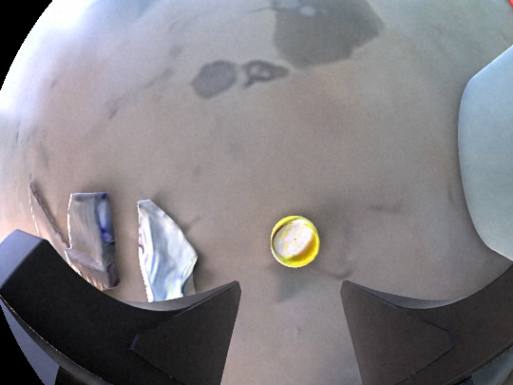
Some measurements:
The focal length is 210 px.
**Question:** which direction should the robot hand go, and how much, to face point (74, 215) straight on
Measure in inches. Write numbers in words.
**Answer:** left: ten inches, up: zero inches

**Question:** Which of the yellow cap and the small whitish chunk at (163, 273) is closer to the fingertips of the robot arm?
**Answer:** the yellow cap

**Question:** In which direction and by how much should the end effector translate sideways to align with point (101, 259) in inches? Write numbers in words.
**Answer:** left: eight inches

**Question:** How much approach distance remains between the fingertips and point (101, 259) in inches? Write numbers in words.
**Answer:** one inch

**Question:** in the cam frame, jaws up or down toward point (161, 209)
**Answer:** up

